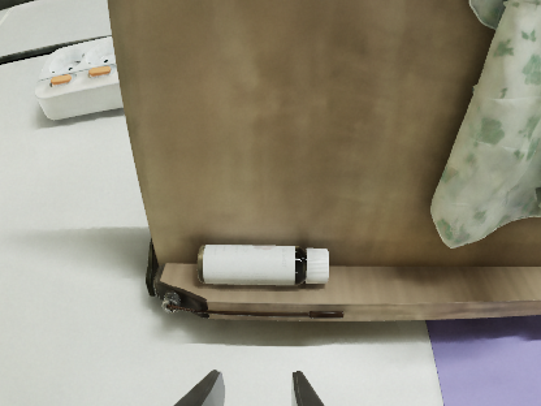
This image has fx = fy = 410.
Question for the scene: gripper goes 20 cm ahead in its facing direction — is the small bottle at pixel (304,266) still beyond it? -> nope
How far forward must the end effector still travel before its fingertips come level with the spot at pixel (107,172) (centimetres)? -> Roughly 22.9 cm.
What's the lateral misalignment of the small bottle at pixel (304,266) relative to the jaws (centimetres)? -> I'd say 2.1 cm right.
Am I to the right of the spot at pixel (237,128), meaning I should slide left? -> yep
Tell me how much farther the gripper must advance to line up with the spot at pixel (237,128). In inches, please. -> Something like 5.1 in.
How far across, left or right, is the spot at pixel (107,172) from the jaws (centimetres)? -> Close to 14.3 cm left.
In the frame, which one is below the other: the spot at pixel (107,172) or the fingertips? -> In the frame, the fingertips are below the spot at pixel (107,172).
